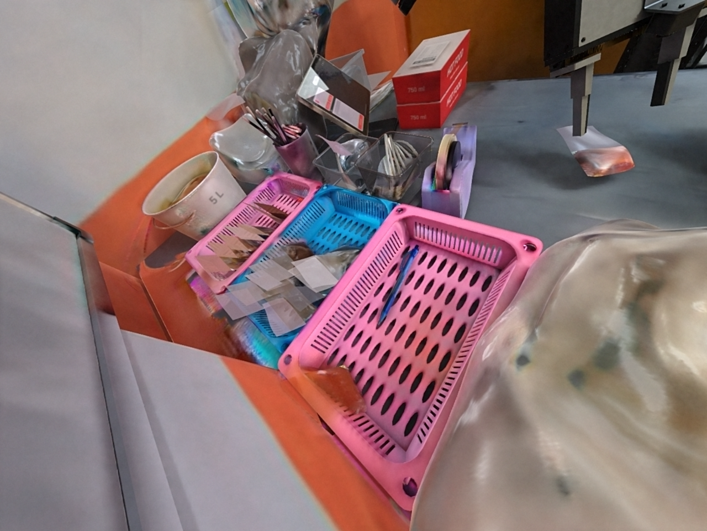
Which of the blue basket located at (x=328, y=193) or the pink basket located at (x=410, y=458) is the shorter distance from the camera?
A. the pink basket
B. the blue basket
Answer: A. the pink basket
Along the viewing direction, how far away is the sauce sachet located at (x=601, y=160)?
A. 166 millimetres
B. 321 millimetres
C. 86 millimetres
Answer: B. 321 millimetres
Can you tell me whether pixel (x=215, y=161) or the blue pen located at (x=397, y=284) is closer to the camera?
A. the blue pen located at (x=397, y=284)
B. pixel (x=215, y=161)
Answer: A. the blue pen located at (x=397, y=284)
